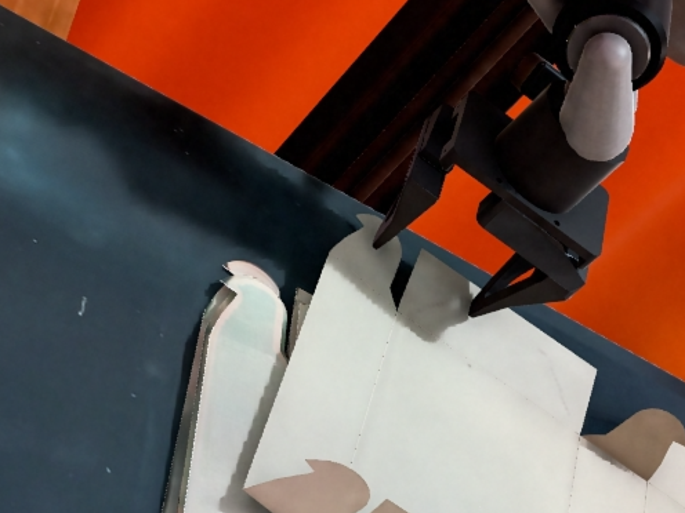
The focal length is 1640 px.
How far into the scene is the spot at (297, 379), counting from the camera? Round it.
0.85 metres.
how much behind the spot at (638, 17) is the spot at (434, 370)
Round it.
0.12 metres.
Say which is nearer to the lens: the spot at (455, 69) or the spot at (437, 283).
The spot at (437, 283).
